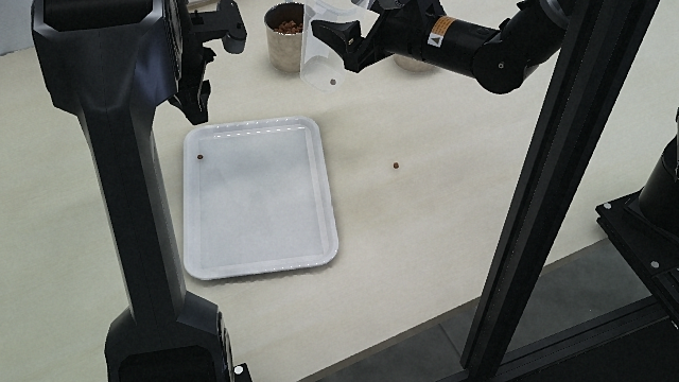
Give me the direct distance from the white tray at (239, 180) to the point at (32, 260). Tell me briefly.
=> 11.1 inches
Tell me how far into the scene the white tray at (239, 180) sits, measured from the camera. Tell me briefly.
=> Somewhere near 36.4 inches.
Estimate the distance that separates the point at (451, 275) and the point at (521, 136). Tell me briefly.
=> About 10.5 inches apart.
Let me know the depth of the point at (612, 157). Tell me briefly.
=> Somewhere near 37.5 inches.
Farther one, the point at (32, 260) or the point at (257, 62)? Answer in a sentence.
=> The point at (257, 62) is the farther one.
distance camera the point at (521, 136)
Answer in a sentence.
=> I'd estimate 38.5 inches.
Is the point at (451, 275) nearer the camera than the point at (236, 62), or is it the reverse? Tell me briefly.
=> Should be the point at (451, 275).
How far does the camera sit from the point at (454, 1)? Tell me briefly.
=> Around 46.4 inches.
